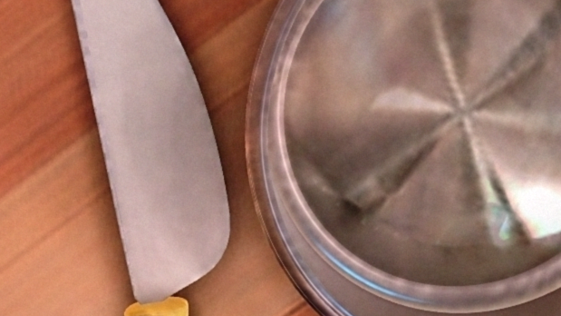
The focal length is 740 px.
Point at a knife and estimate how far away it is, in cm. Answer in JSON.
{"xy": [161, 124], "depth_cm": 15.4}
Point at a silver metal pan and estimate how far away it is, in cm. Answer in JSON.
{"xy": [392, 209], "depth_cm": 16.1}
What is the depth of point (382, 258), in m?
0.163
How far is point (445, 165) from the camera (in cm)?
16.0
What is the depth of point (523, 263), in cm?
16.3
